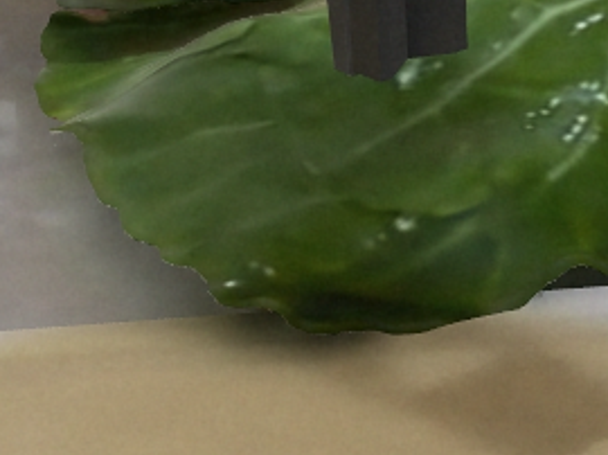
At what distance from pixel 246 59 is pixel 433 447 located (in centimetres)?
11.9

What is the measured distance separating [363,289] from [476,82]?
0.061 meters

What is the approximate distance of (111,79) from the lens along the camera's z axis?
1017mm

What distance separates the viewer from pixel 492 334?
0.919 metres

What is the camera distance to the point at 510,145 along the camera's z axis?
0.950m

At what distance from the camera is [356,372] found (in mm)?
907

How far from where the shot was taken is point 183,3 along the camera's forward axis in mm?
1021

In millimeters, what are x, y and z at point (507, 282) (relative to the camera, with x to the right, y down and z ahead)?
(39, 11, 932)

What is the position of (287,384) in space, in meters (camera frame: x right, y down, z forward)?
(-0.003, 0.029, 0.904)

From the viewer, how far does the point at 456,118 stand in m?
0.960

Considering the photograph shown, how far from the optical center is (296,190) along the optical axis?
93.9 cm

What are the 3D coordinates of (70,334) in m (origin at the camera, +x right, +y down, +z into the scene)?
(-0.044, 0.020, 0.927)

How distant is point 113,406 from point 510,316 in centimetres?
8.0

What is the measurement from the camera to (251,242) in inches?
36.66

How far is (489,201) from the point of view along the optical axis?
93.8 cm
